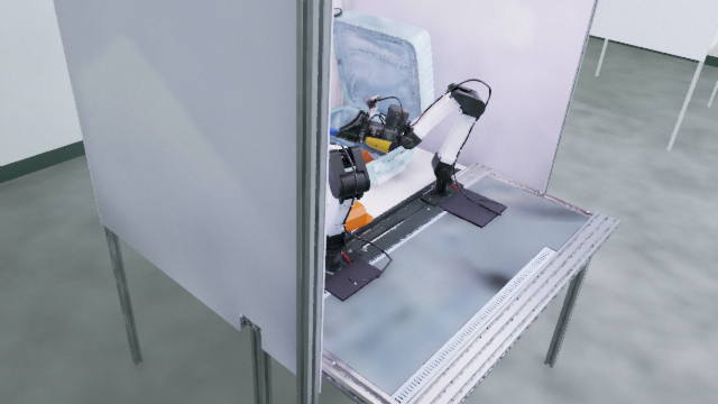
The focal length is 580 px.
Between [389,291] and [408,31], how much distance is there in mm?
969

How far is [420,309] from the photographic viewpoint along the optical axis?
165.1cm

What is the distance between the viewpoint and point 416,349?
152.0 centimetres

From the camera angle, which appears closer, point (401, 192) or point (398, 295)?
point (398, 295)

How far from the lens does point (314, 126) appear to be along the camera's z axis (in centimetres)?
105.0

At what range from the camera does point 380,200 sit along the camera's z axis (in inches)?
83.90

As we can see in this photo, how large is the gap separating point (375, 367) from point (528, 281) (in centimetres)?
60.3

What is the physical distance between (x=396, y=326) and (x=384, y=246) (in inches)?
13.89

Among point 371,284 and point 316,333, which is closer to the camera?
point 316,333

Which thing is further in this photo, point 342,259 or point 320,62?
point 342,259

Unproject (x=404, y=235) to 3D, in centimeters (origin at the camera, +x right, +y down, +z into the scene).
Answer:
(15.1, 11.0, 194.1)

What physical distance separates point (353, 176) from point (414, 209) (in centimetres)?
63.1

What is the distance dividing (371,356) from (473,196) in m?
0.889

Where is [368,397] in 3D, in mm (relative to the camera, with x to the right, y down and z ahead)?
(23, 464, 1380)

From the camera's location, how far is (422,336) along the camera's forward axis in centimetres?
156.2

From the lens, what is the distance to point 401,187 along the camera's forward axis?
87.14 inches

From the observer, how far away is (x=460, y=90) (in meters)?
2.007

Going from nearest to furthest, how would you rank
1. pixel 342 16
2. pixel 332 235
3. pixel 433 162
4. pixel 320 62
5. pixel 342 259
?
1. pixel 320 62
2. pixel 332 235
3. pixel 342 259
4. pixel 433 162
5. pixel 342 16

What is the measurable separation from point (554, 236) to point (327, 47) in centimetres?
129.6

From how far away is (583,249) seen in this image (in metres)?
1.939

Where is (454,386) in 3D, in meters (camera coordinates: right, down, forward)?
(0.234, 0.451, 1.423)

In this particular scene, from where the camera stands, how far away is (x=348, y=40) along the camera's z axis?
230.6 centimetres

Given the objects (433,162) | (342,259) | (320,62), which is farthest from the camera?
(433,162)
